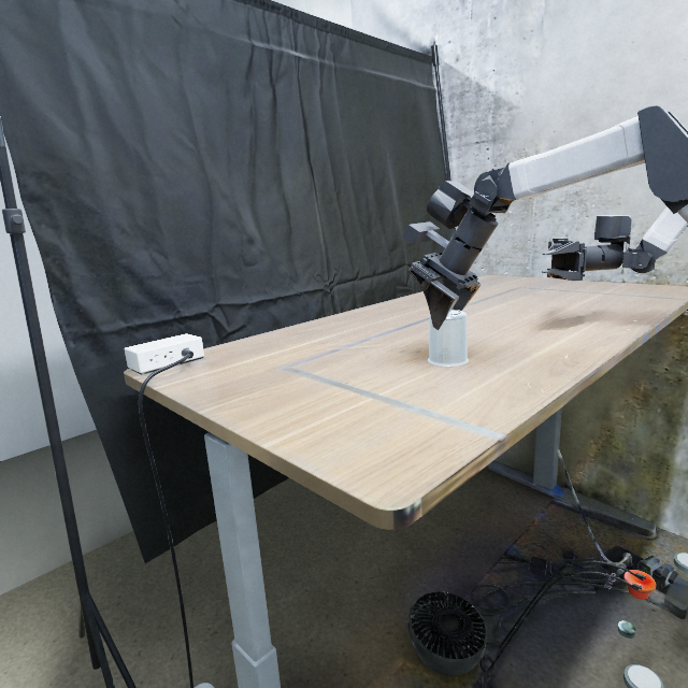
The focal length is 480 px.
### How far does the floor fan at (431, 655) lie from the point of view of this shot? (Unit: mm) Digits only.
1205

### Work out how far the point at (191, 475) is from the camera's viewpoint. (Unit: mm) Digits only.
1205

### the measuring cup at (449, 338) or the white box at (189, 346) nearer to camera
measuring cup

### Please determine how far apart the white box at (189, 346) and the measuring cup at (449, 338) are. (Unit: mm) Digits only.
537

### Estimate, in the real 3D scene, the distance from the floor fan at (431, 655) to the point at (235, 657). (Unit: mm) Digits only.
555

